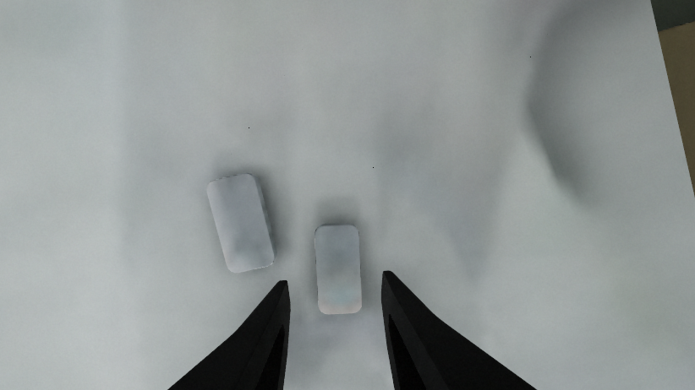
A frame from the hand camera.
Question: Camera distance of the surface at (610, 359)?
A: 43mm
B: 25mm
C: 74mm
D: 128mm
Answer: D

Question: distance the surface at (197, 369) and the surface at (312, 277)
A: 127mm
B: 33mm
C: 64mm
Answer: C

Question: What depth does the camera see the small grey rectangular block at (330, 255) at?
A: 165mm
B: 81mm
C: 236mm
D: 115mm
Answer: D

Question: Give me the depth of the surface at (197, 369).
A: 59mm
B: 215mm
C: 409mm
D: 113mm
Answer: A

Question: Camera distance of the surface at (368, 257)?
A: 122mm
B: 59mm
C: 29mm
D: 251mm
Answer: A

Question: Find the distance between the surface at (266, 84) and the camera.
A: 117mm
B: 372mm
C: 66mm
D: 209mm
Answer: A

